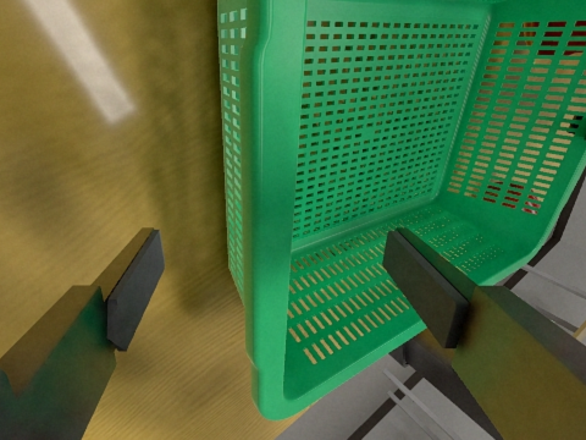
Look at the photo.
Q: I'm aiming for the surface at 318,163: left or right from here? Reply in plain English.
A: Confirmed: right.
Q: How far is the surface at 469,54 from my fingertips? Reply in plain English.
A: approx 31.3 cm
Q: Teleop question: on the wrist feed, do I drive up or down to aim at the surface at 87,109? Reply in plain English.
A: In the picture, up.
